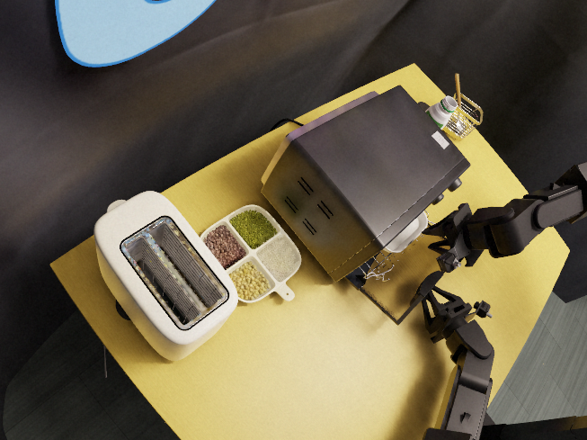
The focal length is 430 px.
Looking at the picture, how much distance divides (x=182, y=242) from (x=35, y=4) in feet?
1.221

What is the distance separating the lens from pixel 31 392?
1127 millimetres

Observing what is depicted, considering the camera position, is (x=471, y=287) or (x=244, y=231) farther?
(x=471, y=287)

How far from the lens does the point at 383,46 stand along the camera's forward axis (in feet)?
5.624

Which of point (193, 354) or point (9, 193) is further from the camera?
point (193, 354)

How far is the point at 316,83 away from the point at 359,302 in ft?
3.069

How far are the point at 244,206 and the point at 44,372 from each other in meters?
0.960

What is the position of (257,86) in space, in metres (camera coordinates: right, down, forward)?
(-0.092, -0.345, 1.066)

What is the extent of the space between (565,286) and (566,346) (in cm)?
35.3

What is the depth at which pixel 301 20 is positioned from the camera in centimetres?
85.9

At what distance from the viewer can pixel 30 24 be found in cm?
32.0

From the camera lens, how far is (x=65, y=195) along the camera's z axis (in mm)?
675

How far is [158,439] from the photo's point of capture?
1210 millimetres

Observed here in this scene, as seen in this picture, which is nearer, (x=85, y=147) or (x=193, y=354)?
(x=85, y=147)

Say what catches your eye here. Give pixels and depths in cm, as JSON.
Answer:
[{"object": "wire basket", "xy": [449, 128], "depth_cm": 115.3}, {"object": "white toaster", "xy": [133, 252], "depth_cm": 60.8}, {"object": "black toaster oven", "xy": [373, 152], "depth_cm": 74.4}, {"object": "white compartment tray", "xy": [253, 255], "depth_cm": 77.2}]

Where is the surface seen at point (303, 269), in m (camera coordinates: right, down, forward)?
(0.019, 0.095, 0.819)

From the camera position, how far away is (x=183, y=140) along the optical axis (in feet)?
3.255

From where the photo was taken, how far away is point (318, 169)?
0.683 metres
